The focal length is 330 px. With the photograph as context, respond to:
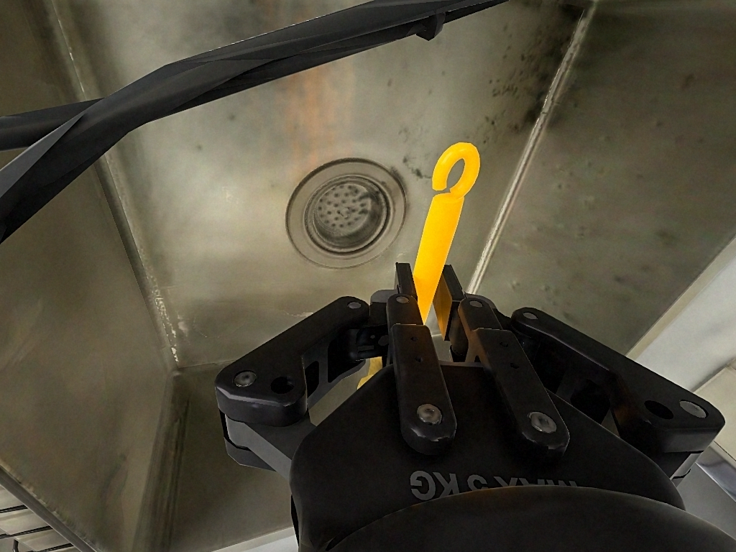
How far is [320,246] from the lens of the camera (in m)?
0.320

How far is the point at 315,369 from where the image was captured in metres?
0.108

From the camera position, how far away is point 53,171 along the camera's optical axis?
0.045 meters

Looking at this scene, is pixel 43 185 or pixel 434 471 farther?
pixel 434 471

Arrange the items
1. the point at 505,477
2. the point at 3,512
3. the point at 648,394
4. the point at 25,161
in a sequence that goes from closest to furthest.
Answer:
the point at 25,161
the point at 505,477
the point at 648,394
the point at 3,512

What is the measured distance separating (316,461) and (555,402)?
0.208ft

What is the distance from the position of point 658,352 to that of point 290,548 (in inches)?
14.70

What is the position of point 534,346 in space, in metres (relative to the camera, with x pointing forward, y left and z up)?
(0.120, -0.060, -0.025)

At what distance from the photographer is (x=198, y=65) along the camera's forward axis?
0.052 m

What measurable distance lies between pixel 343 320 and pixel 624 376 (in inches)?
3.33

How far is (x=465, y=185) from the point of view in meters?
0.123

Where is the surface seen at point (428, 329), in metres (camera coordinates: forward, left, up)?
(0.103, -0.019, -0.017)

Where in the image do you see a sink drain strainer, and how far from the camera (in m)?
[353, 222], 0.340 m

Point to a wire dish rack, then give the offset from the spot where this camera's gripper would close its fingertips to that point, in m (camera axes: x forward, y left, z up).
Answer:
[52, 522], offset (-0.009, 0.182, -0.119)

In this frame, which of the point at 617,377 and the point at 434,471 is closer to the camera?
the point at 434,471

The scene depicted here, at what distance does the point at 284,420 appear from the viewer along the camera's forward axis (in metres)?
0.081

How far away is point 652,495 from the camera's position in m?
0.067

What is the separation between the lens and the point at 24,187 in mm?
44

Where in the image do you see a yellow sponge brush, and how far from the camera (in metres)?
(422, 274), 0.151 metres
